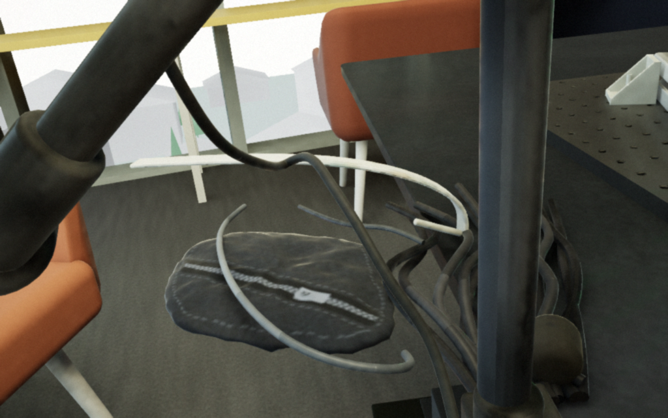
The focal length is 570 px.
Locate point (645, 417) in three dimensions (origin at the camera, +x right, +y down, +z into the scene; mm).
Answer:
(117, 79, 214)

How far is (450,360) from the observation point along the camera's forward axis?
23.9 cm

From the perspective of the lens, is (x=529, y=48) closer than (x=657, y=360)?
Yes

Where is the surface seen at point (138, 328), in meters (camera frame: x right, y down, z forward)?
(-0.553, 0.337, 1.606)

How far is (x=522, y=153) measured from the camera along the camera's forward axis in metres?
0.160

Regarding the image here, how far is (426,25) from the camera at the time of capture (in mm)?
1655

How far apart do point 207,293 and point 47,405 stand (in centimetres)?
129.0

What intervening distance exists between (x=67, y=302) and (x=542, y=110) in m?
0.985

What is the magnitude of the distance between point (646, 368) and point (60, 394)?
4.737ft

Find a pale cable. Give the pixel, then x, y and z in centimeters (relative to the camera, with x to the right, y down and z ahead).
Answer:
(404,365), at (2.8, 6.3, 22.7)

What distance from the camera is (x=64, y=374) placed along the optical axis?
1100 mm

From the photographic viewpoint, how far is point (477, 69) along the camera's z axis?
0.822 m

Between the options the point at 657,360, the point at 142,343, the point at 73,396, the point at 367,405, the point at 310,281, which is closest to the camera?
the point at 657,360

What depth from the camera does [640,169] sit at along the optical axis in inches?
15.67

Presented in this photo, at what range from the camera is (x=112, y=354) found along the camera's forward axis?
4.941ft

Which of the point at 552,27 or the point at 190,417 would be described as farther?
the point at 190,417

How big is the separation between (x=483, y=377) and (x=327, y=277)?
114mm

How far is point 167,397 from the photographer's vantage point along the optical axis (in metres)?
1.333
